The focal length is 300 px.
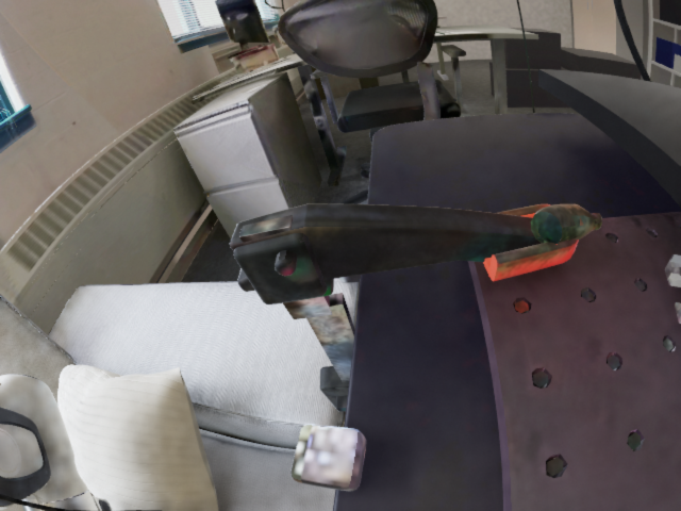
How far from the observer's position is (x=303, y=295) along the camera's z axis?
9.5cm

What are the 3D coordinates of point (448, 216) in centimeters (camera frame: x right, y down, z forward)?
(3.1, -1.1, 8.3)

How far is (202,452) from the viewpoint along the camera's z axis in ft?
0.97

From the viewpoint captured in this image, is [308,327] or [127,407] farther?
[308,327]

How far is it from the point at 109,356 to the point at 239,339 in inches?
12.27

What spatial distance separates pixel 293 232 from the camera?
0.08 metres

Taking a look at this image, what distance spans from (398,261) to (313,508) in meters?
0.38

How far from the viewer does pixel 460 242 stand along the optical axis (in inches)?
3.27

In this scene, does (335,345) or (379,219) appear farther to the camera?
(335,345)

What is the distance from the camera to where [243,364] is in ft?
1.28

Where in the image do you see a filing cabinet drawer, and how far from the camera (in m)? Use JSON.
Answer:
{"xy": [235, 160], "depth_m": 1.131}

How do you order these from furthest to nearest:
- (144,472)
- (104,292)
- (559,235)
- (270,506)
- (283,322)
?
(104,292), (283,322), (270,506), (144,472), (559,235)

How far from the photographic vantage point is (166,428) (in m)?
0.27

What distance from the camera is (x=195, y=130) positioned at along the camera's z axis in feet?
3.48

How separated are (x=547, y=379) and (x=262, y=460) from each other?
433 millimetres

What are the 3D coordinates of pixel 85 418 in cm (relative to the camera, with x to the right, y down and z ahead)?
(-33.7, 21.6, 26.1)

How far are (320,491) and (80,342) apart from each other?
606mm

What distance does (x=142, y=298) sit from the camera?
560 millimetres
